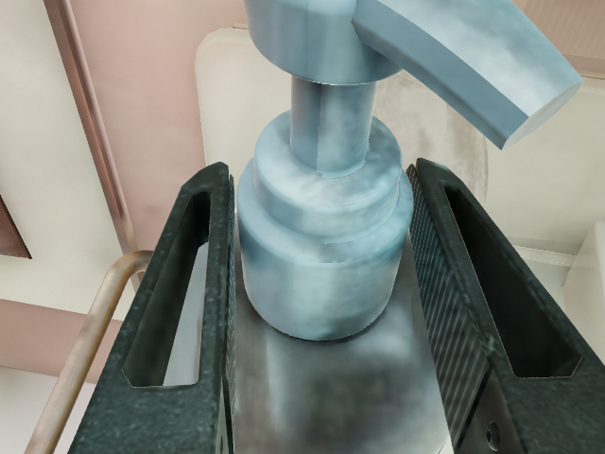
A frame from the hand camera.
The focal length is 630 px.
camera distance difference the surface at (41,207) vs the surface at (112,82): 97 mm
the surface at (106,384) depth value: 72 mm
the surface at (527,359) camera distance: 92 mm
